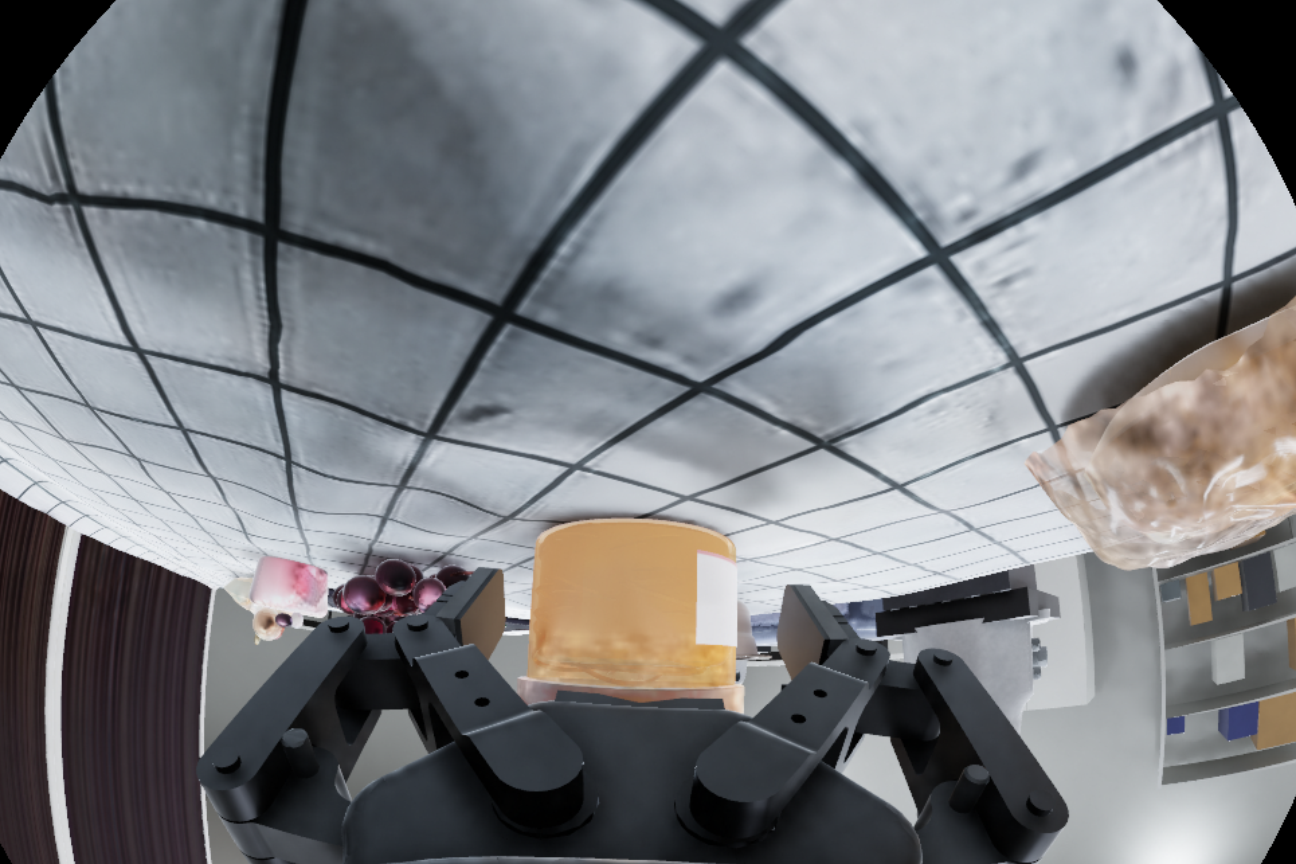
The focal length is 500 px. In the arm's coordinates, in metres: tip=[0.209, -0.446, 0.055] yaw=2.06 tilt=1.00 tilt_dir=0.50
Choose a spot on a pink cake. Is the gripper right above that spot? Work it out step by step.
Pink cake: at (297, 583)
Where the gripper would land: (645, 520)
Offset right in the picture ≈ -0.247 m
Offset up in the picture ≈ -0.147 m
Picture right, in the arm's axes = (cos(yaw), sin(yaw)) = (cos(2.06), sin(2.06)) = (-0.470, 0.883)
Picture up, in the arm's axes = (-sin(yaw), cos(yaw)) = (-0.883, -0.470)
Move = offset right · picture right + offset up · picture up = -0.247 · (-0.470, 0.883) + (-0.147) · (-0.883, -0.470) = (0.246, -0.149) m
New position = tip + move = (0.209, -0.446) + (0.246, -0.149) = (0.455, -0.595) m
Length of the move = √(0.246² + (-0.149)²) = 0.288 m
Lined up (within 0.02 m)? 0.288 ≥ 0.02, so no
